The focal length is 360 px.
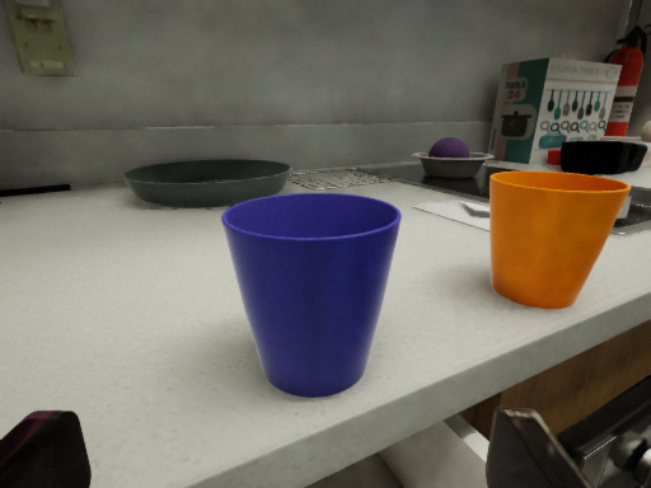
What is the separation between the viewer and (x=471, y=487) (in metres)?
0.214

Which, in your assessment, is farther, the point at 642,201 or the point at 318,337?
the point at 642,201

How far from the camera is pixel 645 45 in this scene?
41.08 inches

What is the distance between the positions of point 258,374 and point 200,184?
13.14 inches

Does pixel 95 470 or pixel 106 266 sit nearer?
pixel 95 470

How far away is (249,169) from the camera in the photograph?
676 mm

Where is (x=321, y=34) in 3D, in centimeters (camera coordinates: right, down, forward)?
(-0.9, -42.7, 72.8)

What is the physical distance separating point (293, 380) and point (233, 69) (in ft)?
2.196

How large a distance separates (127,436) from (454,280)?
22.2 centimetres

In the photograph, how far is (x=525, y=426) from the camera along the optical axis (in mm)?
65

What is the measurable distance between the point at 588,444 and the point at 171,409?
327 millimetres

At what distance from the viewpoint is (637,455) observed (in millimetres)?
342

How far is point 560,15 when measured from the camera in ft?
3.333

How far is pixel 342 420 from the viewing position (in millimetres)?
146

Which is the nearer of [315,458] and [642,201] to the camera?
[315,458]

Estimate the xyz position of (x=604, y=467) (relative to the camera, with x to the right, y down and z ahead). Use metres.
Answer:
(0.238, 0.191, 0.305)

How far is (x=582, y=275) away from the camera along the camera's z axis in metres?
0.216
